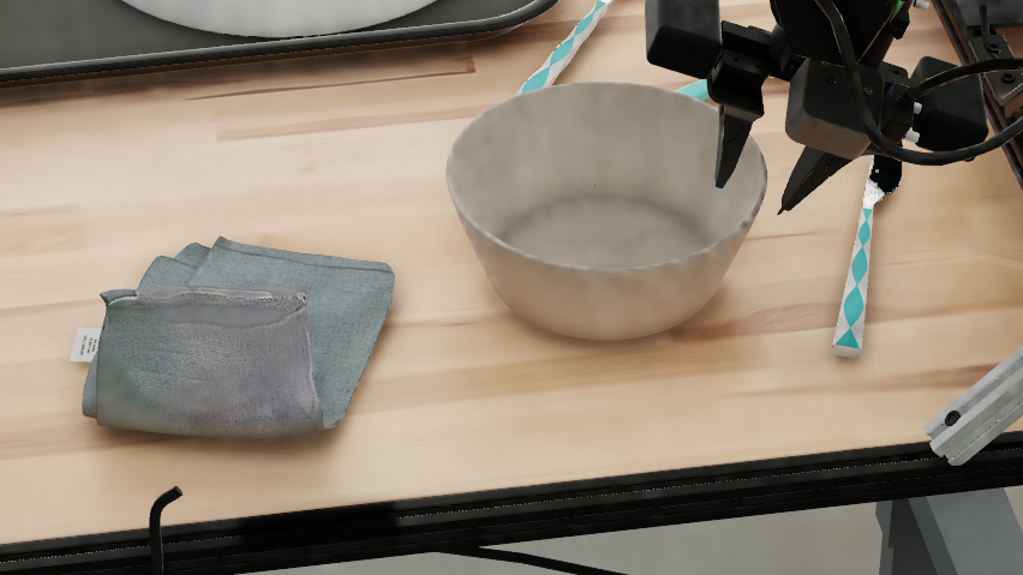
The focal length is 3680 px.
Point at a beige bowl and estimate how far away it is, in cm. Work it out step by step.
Pixel: (579, 220)
Endpoints: (456, 210), (758, 210)
Span in pixels = 758 - 456 = 302 px
Actual span ≈ 16.1 cm
Distance = focal length × actual span / span in pixels = 3680 × 16.1 / 302 = 196.2 cm
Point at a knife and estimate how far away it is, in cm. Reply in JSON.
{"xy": [851, 330], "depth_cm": 191.6}
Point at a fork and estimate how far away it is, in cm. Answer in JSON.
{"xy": [584, 29], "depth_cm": 213.0}
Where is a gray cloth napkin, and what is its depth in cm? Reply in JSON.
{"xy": [207, 353], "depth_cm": 184.0}
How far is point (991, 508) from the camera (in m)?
2.724
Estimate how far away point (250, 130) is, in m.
2.072
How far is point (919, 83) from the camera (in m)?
1.890
